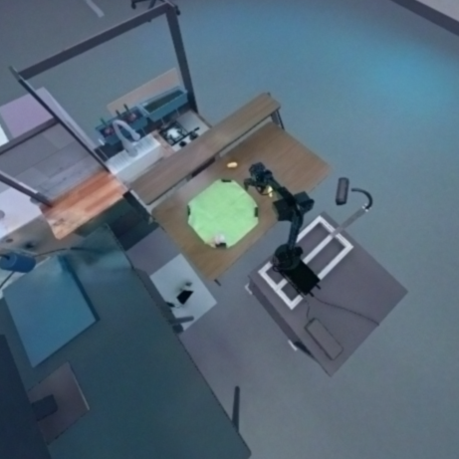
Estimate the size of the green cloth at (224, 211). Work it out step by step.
Actual size: about 29.2 cm
Opposite edges: (198, 234), (247, 193)
Size in the image = sqrt((247 - 198)^2 + (234 - 193)^2) = 64 px
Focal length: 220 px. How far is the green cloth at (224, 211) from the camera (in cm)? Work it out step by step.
Depth = focal length * actual size / size in the image = 220 * 29.2 / 64 = 100.4 cm
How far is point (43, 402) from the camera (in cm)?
77.3
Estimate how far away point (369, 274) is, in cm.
94.2
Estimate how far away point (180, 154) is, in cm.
97.1
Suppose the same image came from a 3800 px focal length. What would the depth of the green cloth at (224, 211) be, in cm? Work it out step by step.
Depth = focal length * actual size / size in the image = 3800 * 29.2 / 64 = 1733.8 cm
